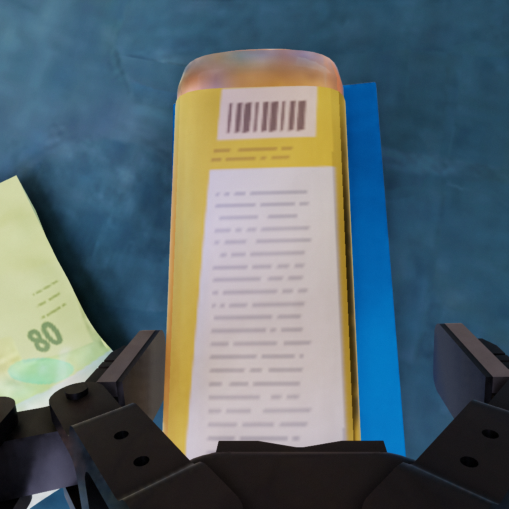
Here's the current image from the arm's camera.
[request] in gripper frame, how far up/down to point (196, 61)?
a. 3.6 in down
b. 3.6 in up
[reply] b. 3.6 in up
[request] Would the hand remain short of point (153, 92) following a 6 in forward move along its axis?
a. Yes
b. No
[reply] b. No
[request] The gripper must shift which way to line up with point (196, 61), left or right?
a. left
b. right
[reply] a. left
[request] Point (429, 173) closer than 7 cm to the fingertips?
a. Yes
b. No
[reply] b. No
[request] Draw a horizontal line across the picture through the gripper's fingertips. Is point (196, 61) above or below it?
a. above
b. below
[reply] a. above
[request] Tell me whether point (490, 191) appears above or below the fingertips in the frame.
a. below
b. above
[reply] b. above
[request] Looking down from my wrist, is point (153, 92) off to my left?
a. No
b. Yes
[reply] b. Yes
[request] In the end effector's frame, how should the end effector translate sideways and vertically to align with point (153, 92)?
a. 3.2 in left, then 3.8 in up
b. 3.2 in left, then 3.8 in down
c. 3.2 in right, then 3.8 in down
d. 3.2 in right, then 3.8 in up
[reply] a. 3.2 in left, then 3.8 in up
